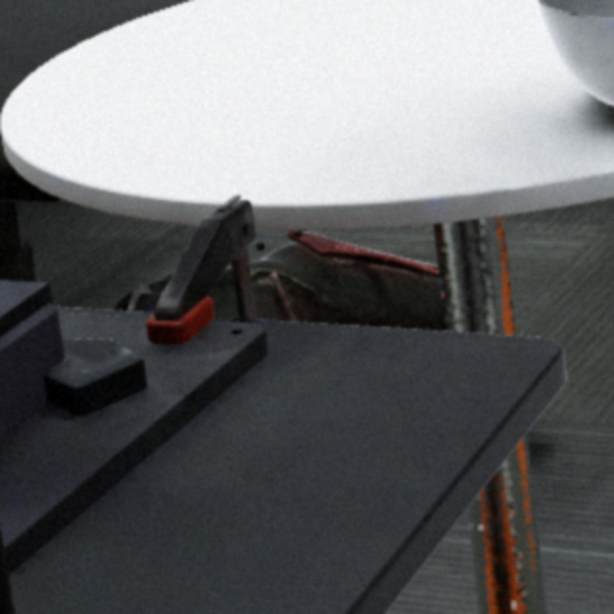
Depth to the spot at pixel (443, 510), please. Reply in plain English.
I'd say 1.14 m.

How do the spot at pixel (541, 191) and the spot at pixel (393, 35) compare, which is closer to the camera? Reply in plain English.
The spot at pixel (541, 191) is closer.

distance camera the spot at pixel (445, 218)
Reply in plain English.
The camera is 1.53 m from the spot at pixel (445, 218).

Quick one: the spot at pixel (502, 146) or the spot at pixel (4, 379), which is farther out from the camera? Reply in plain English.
I'd go with the spot at pixel (502, 146).

